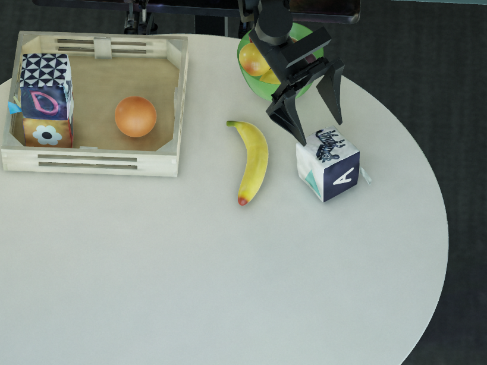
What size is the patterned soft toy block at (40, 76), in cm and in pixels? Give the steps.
True size ≈ 11.2 cm
Opposite edges: (38, 119), (42, 53)
Apparent size = √((42 − 38)² + (119 − 53)²) = 66 px
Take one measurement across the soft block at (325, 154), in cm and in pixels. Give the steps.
True size ≈ 11.3 cm
Opposite edges: (316, 131), (341, 193)
Apparent size = √((341 − 316)² + (193 − 131)²) = 67 px
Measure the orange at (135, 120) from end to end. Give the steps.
True size ≈ 7.1 cm
Opposite edges: (135, 95), (135, 137)
Apparent size = 137 − 95 = 42 px
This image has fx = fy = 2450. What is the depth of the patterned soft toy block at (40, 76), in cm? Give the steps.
Distance = focal length × true size ÷ apparent size = 2450 × 11.2 ÷ 66 = 415.8 cm
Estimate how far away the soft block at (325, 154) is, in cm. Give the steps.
Distance = focal length × true size ÷ apparent size = 2450 × 11.3 ÷ 67 = 413.2 cm
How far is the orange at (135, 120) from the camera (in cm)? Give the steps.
Distance = focal length × true size ÷ apparent size = 2450 × 7.1 ÷ 42 = 414.2 cm
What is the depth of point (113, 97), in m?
4.31
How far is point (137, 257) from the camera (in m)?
4.08
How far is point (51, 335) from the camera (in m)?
3.97
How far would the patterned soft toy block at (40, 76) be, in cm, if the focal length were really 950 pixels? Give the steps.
Distance = focal length × true size ÷ apparent size = 950 × 11.2 ÷ 66 = 161.2 cm
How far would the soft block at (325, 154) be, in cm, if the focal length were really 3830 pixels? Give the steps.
Distance = focal length × true size ÷ apparent size = 3830 × 11.3 ÷ 67 = 646.0 cm
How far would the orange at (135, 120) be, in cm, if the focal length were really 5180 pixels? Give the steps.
Distance = focal length × true size ÷ apparent size = 5180 × 7.1 ÷ 42 = 875.7 cm
